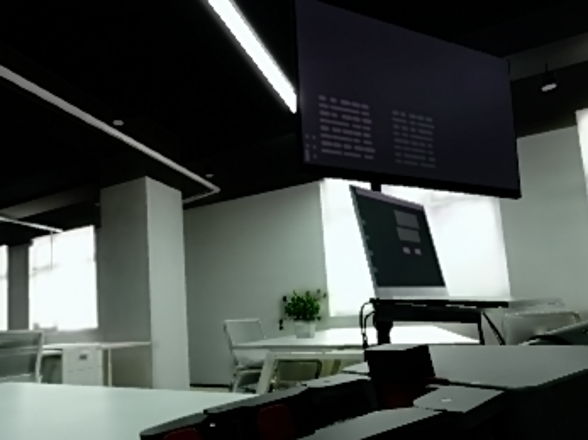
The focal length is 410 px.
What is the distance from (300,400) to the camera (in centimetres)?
31.3

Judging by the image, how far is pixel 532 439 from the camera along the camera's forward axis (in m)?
0.234

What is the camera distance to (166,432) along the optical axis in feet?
0.853

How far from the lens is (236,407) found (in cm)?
29.7

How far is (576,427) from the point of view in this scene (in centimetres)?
24.1

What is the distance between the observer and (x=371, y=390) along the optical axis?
1.062ft

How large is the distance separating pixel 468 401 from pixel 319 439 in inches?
3.36

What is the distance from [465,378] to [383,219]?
706mm

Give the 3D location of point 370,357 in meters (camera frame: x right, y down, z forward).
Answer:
(0.054, 0.107, 0.315)

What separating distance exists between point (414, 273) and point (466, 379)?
29.07 inches

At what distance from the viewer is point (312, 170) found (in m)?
0.843

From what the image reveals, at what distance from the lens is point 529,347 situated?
0.344 m

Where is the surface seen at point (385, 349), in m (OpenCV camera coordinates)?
(0.061, 0.096, 0.302)

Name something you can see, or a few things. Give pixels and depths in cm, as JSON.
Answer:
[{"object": "laptop computer", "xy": [419, 273], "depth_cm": 101.5}]
